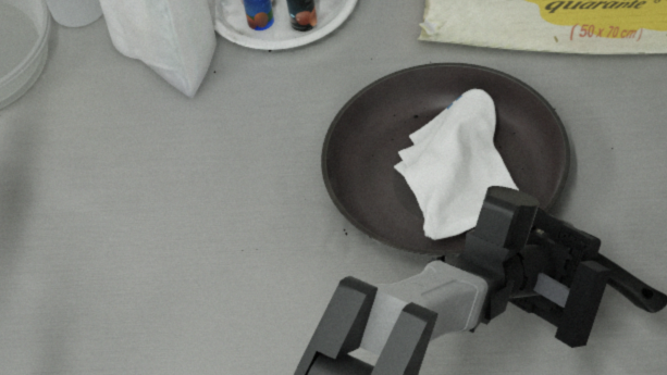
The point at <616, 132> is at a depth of 5.9 ft.
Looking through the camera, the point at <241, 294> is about 5.5 ft away.
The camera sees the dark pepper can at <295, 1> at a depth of 6.2 ft.
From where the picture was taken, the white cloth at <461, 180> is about 5.6 ft away.
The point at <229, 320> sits 5.5 ft from the camera.
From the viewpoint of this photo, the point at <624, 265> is 5.4 ft away.
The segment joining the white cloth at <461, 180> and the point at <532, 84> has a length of 0.7 ft.
